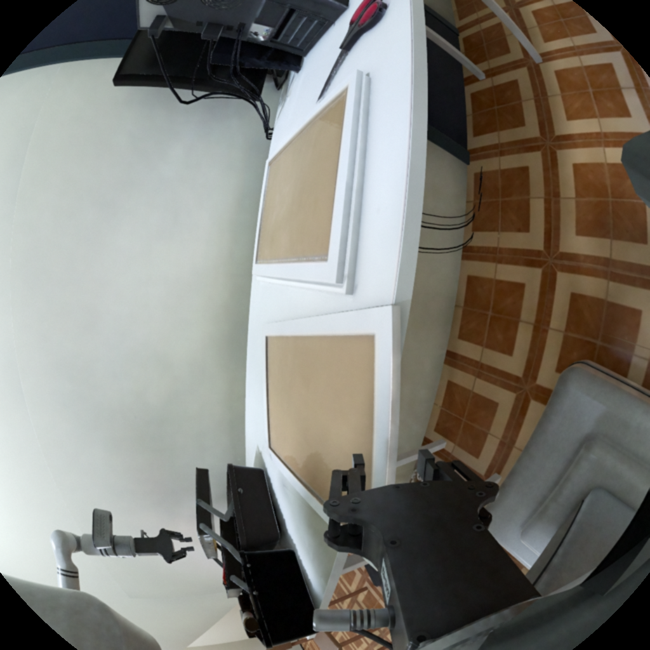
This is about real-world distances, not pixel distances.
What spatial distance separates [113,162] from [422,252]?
2.925 ft

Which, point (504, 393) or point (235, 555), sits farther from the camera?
point (504, 393)

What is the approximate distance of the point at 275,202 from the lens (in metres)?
0.430

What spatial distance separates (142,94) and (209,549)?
1033 millimetres

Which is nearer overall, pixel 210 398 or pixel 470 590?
pixel 470 590

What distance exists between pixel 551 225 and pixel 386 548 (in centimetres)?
96.8

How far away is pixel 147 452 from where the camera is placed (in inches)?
23.49

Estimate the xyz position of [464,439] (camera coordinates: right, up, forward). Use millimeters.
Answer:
(538, -440, 929)

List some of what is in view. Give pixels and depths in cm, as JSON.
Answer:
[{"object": "black toolbox", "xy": [281, 606], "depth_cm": 28.2}]

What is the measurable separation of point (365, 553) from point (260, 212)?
0.535 meters

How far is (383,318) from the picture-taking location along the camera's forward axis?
0.203 metres

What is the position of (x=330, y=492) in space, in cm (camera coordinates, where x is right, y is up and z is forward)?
(0.3, -8.7, 12.9)

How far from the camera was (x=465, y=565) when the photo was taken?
61 mm

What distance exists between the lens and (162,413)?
0.602m

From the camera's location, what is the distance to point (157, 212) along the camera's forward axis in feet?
1.660

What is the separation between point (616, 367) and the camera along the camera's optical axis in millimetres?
466

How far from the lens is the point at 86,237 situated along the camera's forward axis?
438 mm

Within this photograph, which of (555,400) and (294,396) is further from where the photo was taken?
(555,400)
